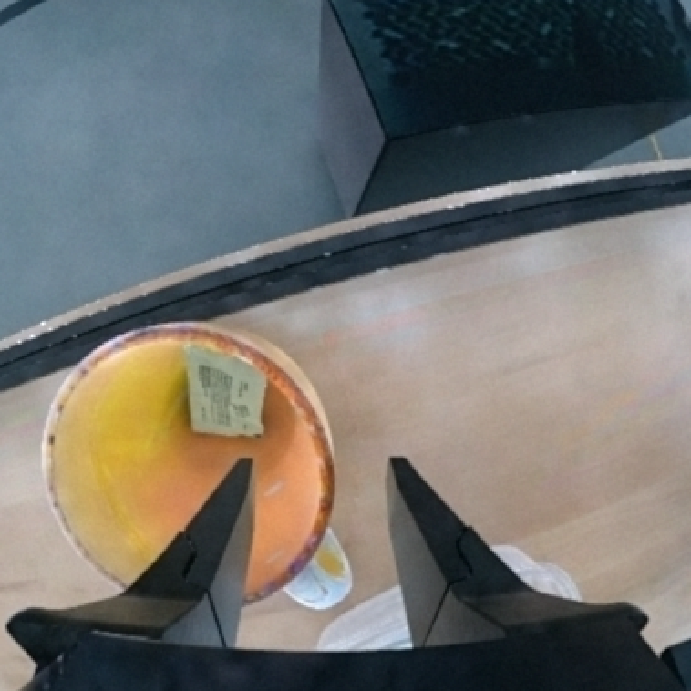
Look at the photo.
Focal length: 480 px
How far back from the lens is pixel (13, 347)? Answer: About 19.2cm.
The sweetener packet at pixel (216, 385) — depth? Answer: About 18.4cm.
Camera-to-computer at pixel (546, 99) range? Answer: About 50.3cm.
